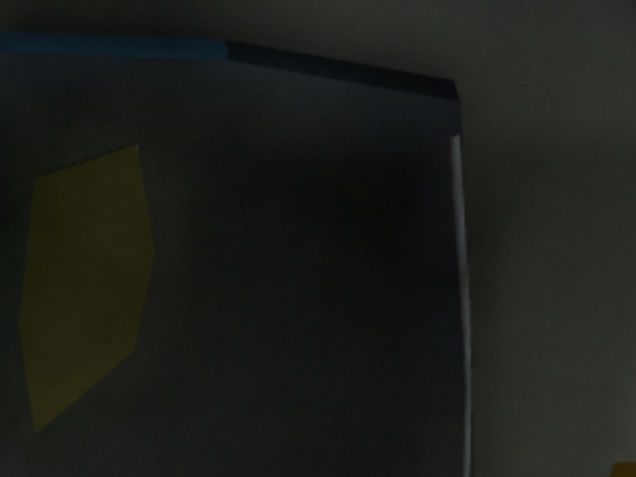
The range from the camera to point <285, 170> is 7.9 inches.
Point <407, 149> is at a depth of 7.9 inches.
The distance separating point <124, 242> and point <180, 319> is roughly 0.6 inches.
In this image, the depth of point <69, 193> is roughly 7.9 inches.
Measured from the camera, point <124, 242> is 8.1 inches away.
